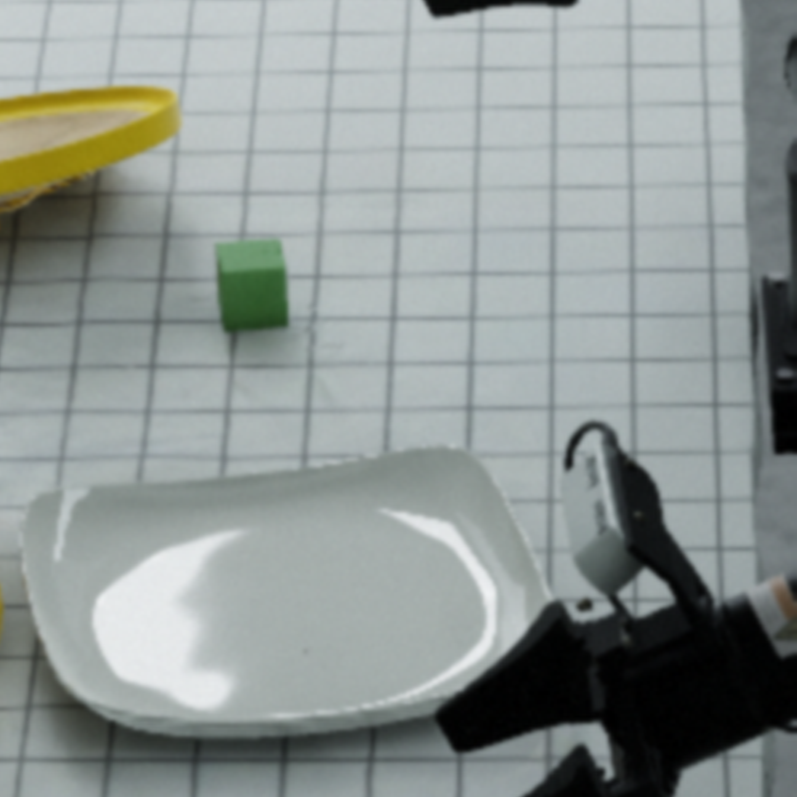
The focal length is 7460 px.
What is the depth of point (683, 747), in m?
3.09
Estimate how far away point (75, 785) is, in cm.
336.3
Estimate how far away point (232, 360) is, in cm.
371.5
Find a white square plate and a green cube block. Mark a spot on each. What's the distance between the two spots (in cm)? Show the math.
White square plate: at (283, 641), depth ~ 345.4 cm
Green cube block: at (248, 273), depth ~ 372.5 cm
Gap across the image ~ 17.4 cm
Depth gap = 372.5 - 345.4 = 27.1 cm
Straight-line distance = sqrt(gap across the image**2 + depth gap**2) = sqrt(17.4**2 + 27.1**2) = 32.2 cm
